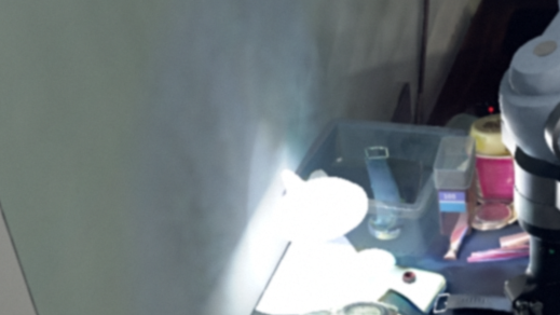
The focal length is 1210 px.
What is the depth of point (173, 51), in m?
1.077
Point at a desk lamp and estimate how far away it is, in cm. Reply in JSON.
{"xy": [313, 206], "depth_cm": 122.0}
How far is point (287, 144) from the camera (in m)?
1.375
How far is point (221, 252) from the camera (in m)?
1.225
